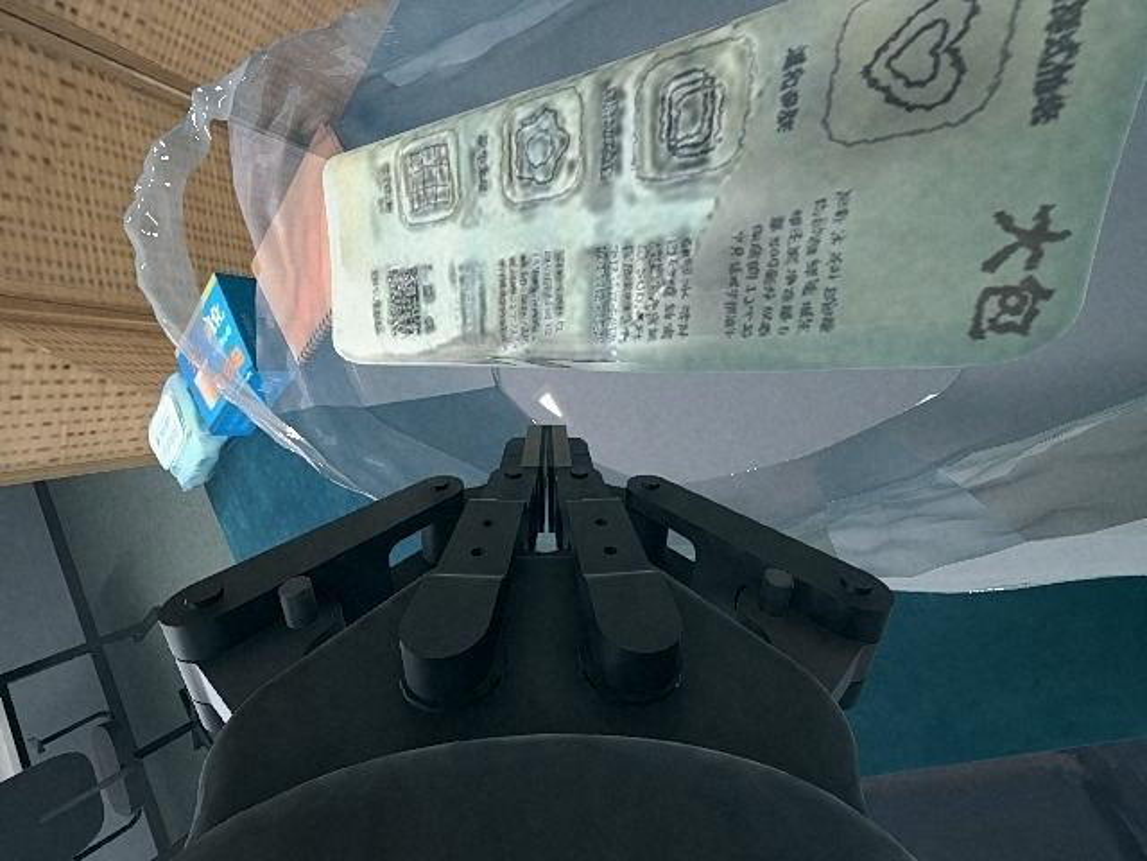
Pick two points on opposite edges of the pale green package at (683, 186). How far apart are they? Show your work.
Physical size ≈ 26.0 cm
Endpoints: (324, 186), (1110, 186)
Size in the image = 1110 - 324 = 786 px
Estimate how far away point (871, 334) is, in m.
0.110
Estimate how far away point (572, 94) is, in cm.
14.2
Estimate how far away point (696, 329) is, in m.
0.131
